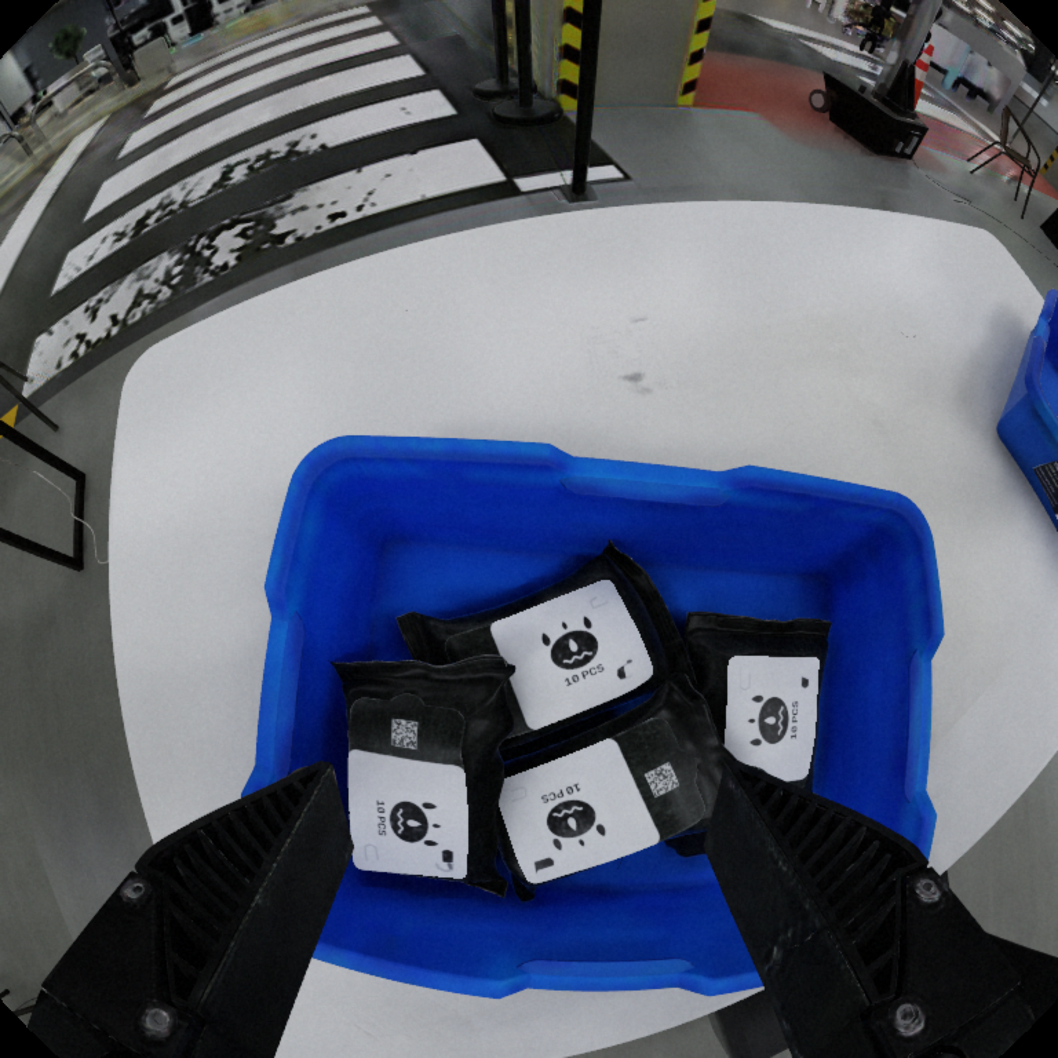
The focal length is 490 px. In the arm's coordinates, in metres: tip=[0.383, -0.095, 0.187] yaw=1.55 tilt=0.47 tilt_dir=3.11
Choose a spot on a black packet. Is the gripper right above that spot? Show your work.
Black packet: pixel (438, 796)
Going straight down, the gripper lands at: (528, 731)
Offset right in the picture ≈ -0.037 m
Offset up in the picture ≈ -0.028 m
Picture right, in the arm's axes = (cos(yaw), sin(yaw)) = (cos(1.55), sin(1.55)) = (0.021, 1.000)
Picture up, in the arm's axes = (-sin(yaw), cos(yaw)) = (-1.000, 0.021)
Move = offset right × picture right + offset up × picture up = -0.037 × (0.021, 1.000) + (-0.028) × (-1.000, 0.021) = (0.027, -0.038) m
Target = tip + move = (0.383, -0.095) + (0.027, -0.038) = (0.410, -0.133) m
Distance to move = √(0.027² + (-0.038)²) = 0.047 m
Lined up (within 0.02 m)? 0.047 ≥ 0.02, so no
